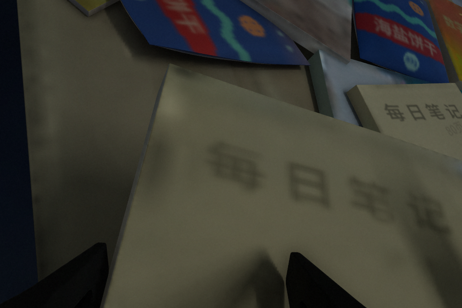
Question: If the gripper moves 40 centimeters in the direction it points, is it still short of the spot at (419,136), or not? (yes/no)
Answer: no

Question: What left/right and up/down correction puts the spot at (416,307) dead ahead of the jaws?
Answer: 9.1 centimeters to the right and 3.2 centimeters down

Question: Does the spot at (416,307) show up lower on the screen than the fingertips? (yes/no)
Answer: yes

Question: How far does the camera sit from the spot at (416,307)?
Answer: approx. 12.3 centimeters

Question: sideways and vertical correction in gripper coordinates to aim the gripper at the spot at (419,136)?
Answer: 23.9 centimeters to the right and 4.1 centimeters down

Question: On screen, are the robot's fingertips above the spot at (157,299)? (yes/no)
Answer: yes

